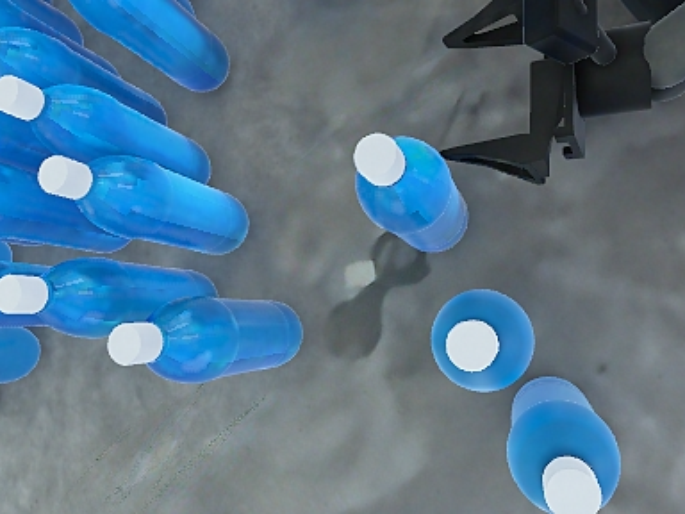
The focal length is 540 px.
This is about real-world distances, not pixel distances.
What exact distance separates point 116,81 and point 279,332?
350 millimetres

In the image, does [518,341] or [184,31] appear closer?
[518,341]

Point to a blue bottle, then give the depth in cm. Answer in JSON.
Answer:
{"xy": [439, 204], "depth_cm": 41.6}

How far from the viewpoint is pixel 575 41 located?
28.8cm

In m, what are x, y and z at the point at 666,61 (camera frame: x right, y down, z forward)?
(0.199, -0.120, 0.321)

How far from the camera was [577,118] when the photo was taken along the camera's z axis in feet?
1.173

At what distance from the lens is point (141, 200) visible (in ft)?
1.605

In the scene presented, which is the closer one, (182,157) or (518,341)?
(518,341)

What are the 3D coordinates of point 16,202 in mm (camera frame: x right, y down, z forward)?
(-322, -54, 557)

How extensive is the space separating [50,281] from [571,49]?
1.435 ft

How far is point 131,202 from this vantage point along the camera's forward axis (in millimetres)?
483

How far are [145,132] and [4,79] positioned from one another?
133 mm

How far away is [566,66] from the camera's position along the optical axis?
0.347 metres

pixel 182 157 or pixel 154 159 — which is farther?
pixel 182 157

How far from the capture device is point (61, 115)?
497 millimetres

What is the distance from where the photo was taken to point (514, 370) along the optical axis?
0.368 meters

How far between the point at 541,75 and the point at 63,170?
365mm

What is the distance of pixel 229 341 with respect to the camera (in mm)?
469
